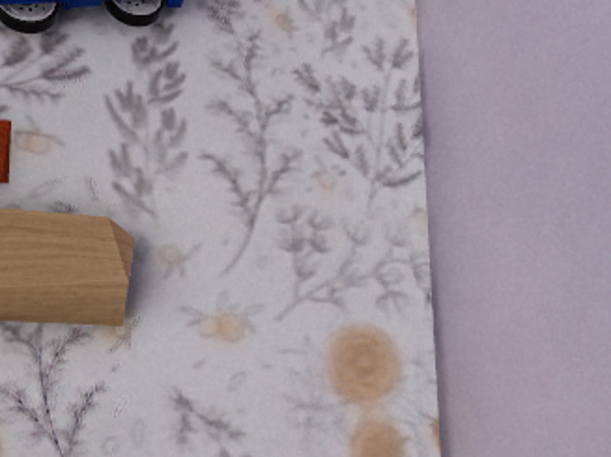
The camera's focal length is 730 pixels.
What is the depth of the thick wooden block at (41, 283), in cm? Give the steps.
True size ≈ 4.4 cm
Endpoints: (38, 322), (47, 212)
Size in the image = sqrt((47 - 38)^2 + (322 - 212)^2) = 110 px
Distance from the camera = focal length * true size / size in the image = 730 * 4.4 / 110 = 29.2 cm
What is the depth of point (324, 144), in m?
0.384
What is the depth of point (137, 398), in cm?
30.0
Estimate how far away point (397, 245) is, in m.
0.382
